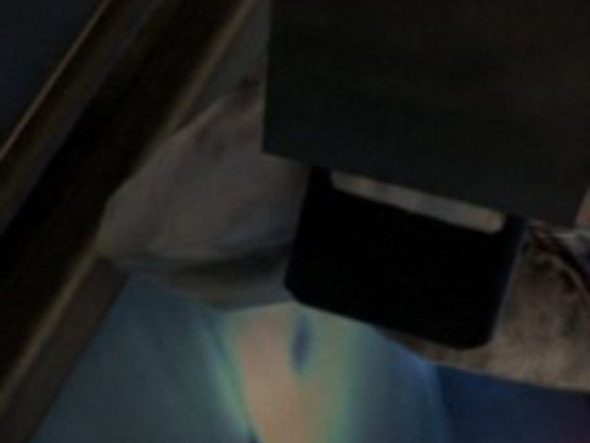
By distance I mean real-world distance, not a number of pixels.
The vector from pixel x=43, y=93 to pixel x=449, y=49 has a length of 6 in.
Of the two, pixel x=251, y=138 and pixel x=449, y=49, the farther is pixel x=251, y=138.
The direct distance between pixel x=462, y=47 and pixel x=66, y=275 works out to 5 in.
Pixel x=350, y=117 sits 9 in from the camera.
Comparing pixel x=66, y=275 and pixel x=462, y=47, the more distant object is pixel x=66, y=275.
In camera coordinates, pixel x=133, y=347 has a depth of 14 in.
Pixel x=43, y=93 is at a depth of 14 in.
